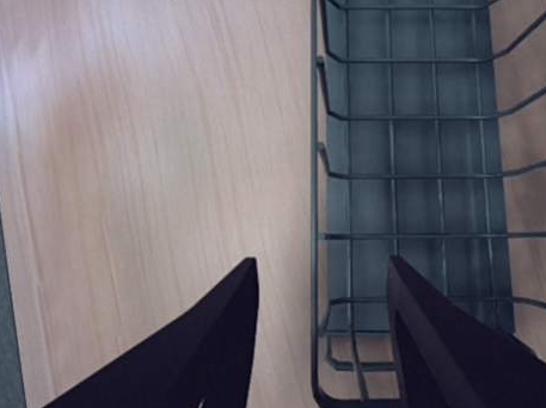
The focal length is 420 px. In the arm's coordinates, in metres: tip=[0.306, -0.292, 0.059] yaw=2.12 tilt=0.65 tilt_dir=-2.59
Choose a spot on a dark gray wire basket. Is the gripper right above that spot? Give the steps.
Dark gray wire basket: pixel (387, 198)
Going straight down, the gripper lands at: (323, 258)
Offset right in the picture ~ 0.032 m
Offset up in the picture ~ 0.029 m
Picture right, in the arm's axes = (cos(yaw), sin(yaw)) = (cos(2.12), sin(2.12)) = (-0.522, 0.853)
Picture up, in the arm's axes = (-sin(yaw), cos(yaw)) = (-0.853, -0.522)
Move = offset right * picture right + offset up * picture up = 0.032 * (-0.522, 0.853) + 0.029 * (-0.853, -0.522) = (-0.041, 0.012) m
Target = tip + move = (0.306, -0.292) + (-0.041, 0.012) = (0.265, -0.280) m
Distance to move = sqrt((-0.041)**2 + 0.012**2) = 0.043 m
Lined up (within 0.02 m)? 0.043 >= 0.02, so no
